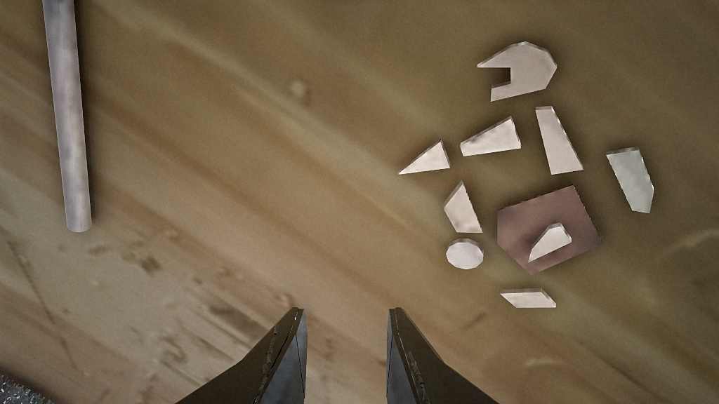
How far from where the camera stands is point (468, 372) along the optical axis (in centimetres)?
21.2

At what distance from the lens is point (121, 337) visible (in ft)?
0.793

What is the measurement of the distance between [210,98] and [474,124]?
2.67 inches

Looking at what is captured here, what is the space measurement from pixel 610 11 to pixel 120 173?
138 millimetres

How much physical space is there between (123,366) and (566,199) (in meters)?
0.173

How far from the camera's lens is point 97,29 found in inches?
6.77

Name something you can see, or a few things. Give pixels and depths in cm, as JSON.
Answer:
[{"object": "long thin rod", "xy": [78, 212], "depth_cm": 20.1}, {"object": "wood chip", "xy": [550, 126], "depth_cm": 15.6}, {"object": "notched flat scrap", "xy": [526, 68], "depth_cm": 15.0}, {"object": "pinkish-brown flat polygon", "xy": [555, 210], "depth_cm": 16.8}]

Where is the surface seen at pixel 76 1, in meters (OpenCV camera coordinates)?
(-0.070, -0.050, 0.169)

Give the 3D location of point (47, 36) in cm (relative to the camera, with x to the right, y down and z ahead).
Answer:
(-7.7, -4.1, 16.8)

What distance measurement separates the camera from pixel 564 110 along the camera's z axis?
0.512ft

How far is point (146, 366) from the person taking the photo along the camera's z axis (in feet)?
0.813

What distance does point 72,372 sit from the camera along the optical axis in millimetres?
261

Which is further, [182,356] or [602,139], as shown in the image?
[182,356]

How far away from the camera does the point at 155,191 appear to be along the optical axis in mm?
199

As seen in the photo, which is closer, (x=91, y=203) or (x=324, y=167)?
(x=324, y=167)

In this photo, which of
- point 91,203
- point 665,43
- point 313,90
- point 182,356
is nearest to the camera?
point 665,43

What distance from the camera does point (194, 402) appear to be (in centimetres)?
9.0

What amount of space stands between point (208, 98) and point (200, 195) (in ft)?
0.106
